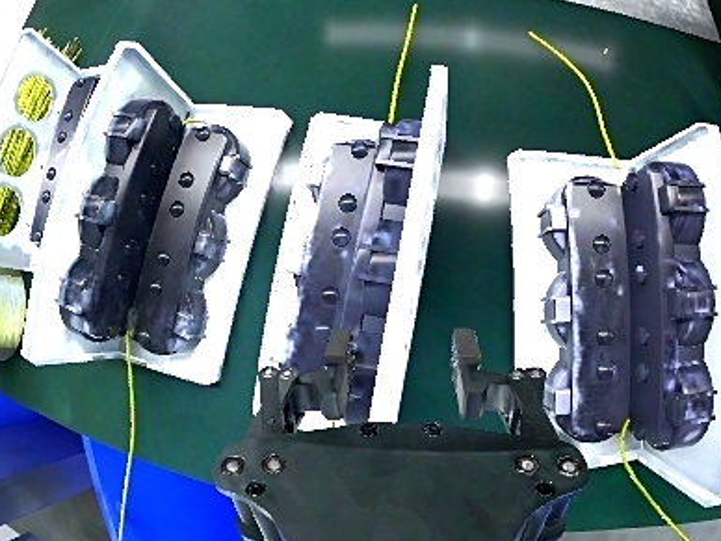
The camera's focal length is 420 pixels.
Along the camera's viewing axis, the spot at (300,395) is 0.13 m out.
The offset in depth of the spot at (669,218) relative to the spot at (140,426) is -0.10 m.
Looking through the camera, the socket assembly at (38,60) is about 0.25 m away.
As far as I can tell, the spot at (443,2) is 0.25 m from the camera.
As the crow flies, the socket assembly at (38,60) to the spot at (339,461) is 0.38 m.
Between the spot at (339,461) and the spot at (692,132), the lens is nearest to the spot at (339,461).
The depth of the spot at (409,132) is 0.17 m.
